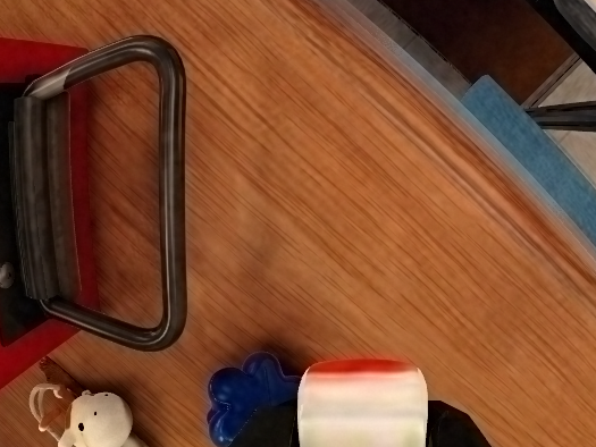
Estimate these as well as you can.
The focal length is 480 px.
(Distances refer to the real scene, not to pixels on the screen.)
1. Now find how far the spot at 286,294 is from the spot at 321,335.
Around 0.8 inches.
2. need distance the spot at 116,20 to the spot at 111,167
Looks like 2.3 inches.
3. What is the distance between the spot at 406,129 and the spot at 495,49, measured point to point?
roughly 20.6 inches
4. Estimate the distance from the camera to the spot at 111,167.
Looks like 7.4 inches.
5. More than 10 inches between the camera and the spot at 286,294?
Nope
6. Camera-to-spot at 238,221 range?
Maybe 7.1 inches.
